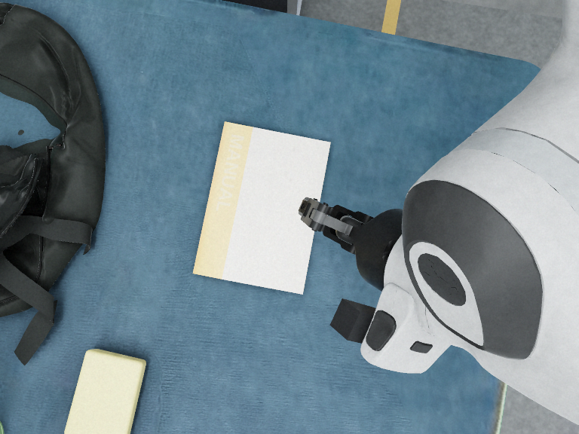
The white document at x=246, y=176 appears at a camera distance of 59 centimetres.
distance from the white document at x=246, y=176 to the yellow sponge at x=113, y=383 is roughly 31 centimetres
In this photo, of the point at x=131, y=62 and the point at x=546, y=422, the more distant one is the point at x=546, y=422.
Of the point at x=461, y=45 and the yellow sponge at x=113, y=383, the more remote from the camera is the point at x=461, y=45.
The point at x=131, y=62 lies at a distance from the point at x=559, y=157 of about 57 centimetres.
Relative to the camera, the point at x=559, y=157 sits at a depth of 20 centimetres.
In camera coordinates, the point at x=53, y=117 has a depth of 59 centimetres.
